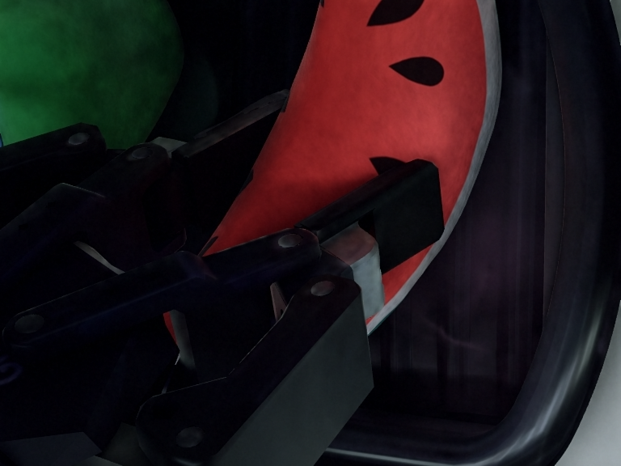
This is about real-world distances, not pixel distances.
| distance from the spot at pixel x=302, y=390 to the spot at pixel x=378, y=462 | 0.089 m. |
| the spot at pixel x=594, y=91 z distance from camera | 0.352 m. |
| farther from lens, the spot at pixel x=302, y=390 or the spot at pixel x=378, y=462 | The spot at pixel x=378, y=462. |
| farther from viewpoint the spot at pixel x=606, y=452 vs the spot at pixel x=262, y=251 | The spot at pixel x=606, y=452. |
